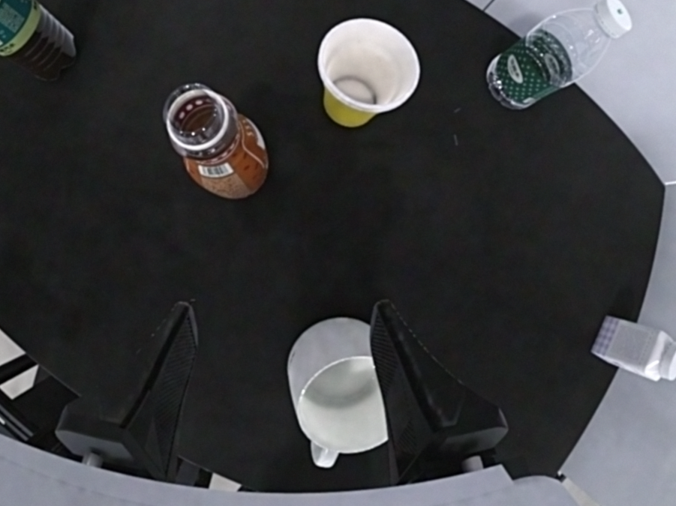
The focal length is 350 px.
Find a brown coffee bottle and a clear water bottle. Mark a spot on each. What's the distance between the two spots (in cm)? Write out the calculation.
Brown coffee bottle: pixel (194, 121), depth ≈ 20.2 cm
Clear water bottle: pixel (532, 61), depth ≈ 23.8 cm
Gap across the image ≈ 28.0 cm
Depth gap = 23.8 - 20.2 = 3.6 cm
Total distance = sqrt(gap across the image^2 + depth gap^2) = sqrt(28.0^2 + 3.6^2) = 28.2 cm
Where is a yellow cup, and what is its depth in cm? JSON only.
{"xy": [359, 64], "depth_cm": 28.8}
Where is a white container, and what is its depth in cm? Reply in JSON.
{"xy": [617, 337], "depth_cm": 28.4}
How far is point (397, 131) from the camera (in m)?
0.318
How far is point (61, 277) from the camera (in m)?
0.306
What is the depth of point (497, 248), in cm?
31.7
